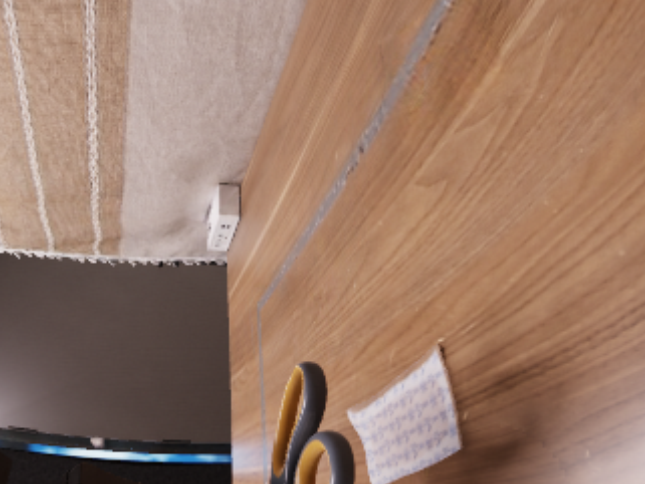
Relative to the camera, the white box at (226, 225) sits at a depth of 0.904 metres.
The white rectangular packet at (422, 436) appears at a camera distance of 0.308 metres.
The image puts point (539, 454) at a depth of 0.215 metres.
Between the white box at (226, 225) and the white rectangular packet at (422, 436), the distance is 0.667 metres.
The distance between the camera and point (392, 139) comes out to 0.380 metres.
